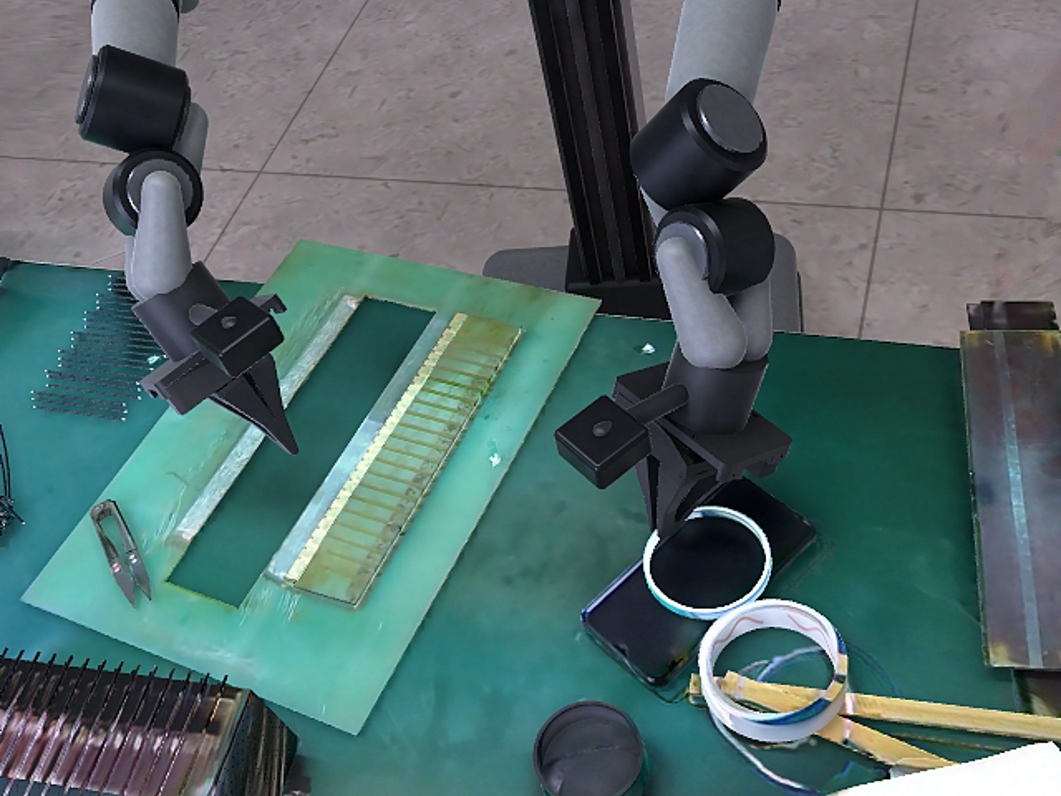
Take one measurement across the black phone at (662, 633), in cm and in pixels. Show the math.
Actual size ≈ 7.6 cm
Edge pixels: (608, 585), (692, 661)
Size in pixels = sqrt((692 - 608)^2 + (661 - 585)^2) = 113 px
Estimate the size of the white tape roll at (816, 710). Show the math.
Actual size ≈ 8.7 cm
Edge pixels: (699, 671), (847, 671)
Size in pixels = 847 - 699 = 148 px
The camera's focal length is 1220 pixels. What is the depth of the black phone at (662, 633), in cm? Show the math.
Depth = focal length * actual size / size in pixels = 1220 * 7.6 / 113 = 82.1 cm
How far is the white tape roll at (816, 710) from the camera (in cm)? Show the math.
Depth = focal length * actual size / size in pixels = 1220 * 8.7 / 148 = 71.7 cm
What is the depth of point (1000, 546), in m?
0.765
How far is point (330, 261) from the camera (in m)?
1.075
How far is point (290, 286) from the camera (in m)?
1.063
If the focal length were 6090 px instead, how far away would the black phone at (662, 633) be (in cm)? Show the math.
Depth = focal length * actual size / size in pixels = 6090 * 7.6 / 113 = 409.6 cm
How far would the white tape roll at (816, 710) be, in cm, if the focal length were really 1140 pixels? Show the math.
Depth = focal length * actual size / size in pixels = 1140 * 8.7 / 148 = 67.0 cm
